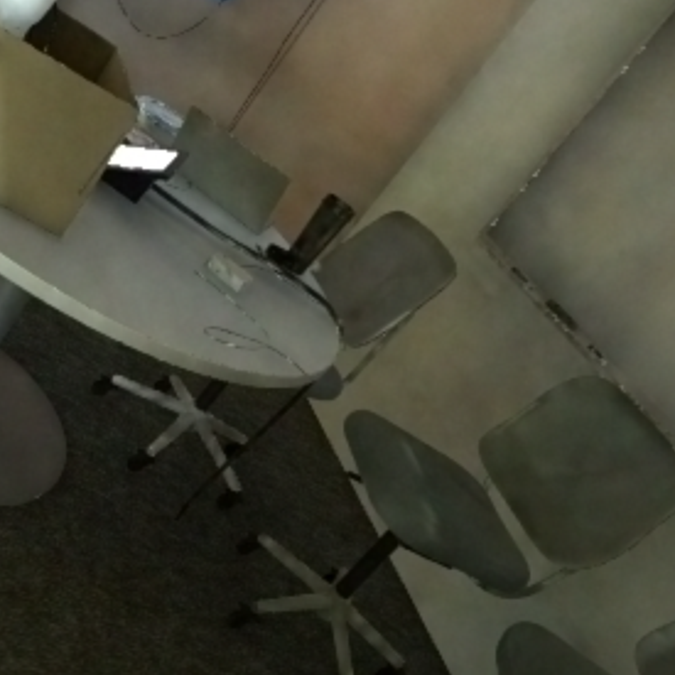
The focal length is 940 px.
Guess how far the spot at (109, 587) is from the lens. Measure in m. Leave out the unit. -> 2.1
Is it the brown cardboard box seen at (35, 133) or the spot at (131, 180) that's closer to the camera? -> brown cardboard box seen at (35, 133)
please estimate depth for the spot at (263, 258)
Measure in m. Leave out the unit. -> 2.1
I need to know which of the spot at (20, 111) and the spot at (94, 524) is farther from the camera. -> spot at (94, 524)
